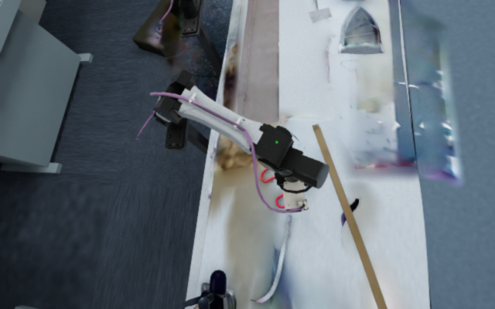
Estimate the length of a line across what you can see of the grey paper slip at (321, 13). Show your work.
Real size ≈ 7.3 cm
Opposite edges: (311, 17), (330, 11)
Apparent size = √((330 - 311)² + (17 - 11)²) = 20 px
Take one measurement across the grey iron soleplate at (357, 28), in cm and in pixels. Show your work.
Real size ≈ 12.5 cm
Opposite edges: (341, 28), (378, 28)
Apparent size = 378 - 341 = 37 px
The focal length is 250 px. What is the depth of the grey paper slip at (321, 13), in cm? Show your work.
Depth = focal length · real size / apparent size = 250 · 7.3 / 20 = 91.2 cm
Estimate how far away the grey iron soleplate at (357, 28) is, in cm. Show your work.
Depth = focal length · real size / apparent size = 250 · 12.5 / 37 = 84.5 cm
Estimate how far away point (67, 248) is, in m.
1.778
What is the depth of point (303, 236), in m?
0.754
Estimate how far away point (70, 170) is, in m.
1.958
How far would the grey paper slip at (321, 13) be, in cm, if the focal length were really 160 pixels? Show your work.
Depth = focal length · real size / apparent size = 160 · 7.3 / 20 = 58.4 cm
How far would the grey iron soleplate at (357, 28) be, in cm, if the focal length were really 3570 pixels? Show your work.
Depth = focal length · real size / apparent size = 3570 · 12.5 / 37 = 1206.1 cm
